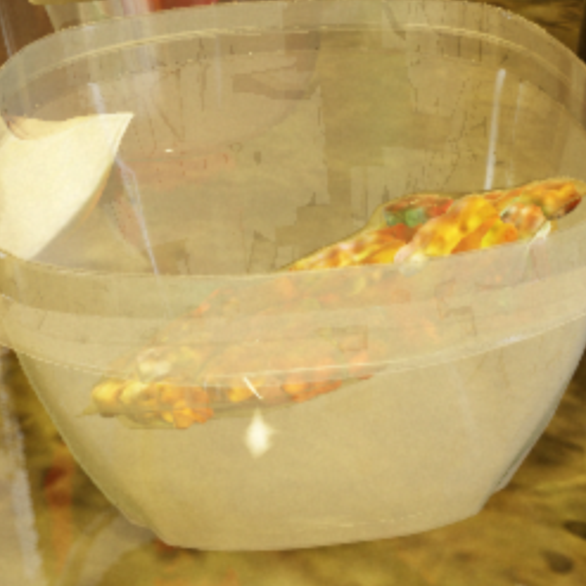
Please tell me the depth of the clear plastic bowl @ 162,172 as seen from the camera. 405 mm.
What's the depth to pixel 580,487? 348 mm.
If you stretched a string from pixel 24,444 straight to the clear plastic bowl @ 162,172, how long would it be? 87 mm.
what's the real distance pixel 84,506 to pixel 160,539 24 mm.
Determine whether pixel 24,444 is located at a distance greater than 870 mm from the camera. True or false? False.
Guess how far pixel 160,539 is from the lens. 340 mm.
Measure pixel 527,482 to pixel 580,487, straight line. 13 mm.
